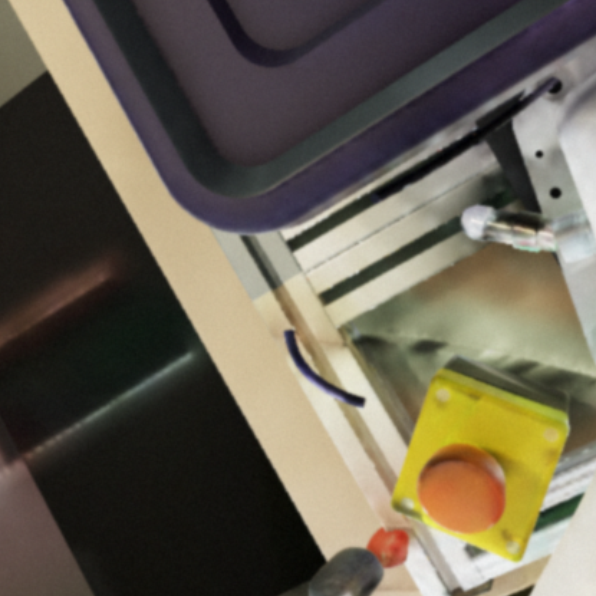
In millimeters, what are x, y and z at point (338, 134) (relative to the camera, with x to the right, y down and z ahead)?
(16, -69, 403)

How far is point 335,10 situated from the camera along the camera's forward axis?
1.353 feet

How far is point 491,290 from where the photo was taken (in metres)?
0.592

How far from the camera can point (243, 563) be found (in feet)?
5.051

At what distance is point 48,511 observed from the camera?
5.390 ft

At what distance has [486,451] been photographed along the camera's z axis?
0.498m

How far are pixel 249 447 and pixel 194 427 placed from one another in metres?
0.094

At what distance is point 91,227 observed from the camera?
1.554 m

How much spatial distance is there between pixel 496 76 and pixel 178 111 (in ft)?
0.456

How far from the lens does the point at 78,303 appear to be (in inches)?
62.06

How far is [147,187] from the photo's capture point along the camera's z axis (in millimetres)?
651

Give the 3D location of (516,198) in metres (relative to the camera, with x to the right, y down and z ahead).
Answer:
(0.122, -0.057, 0.549)
